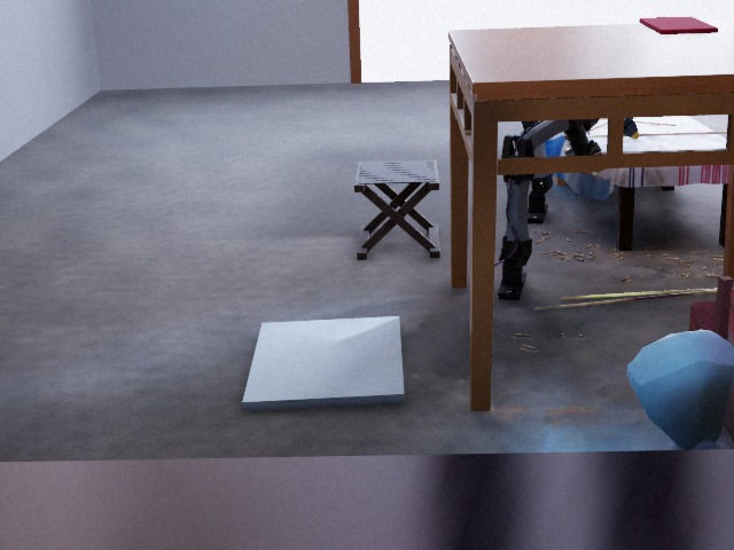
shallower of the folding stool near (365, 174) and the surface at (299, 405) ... The surface at (299, 405).
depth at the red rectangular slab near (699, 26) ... 304 cm.
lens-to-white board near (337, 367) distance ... 291 cm.
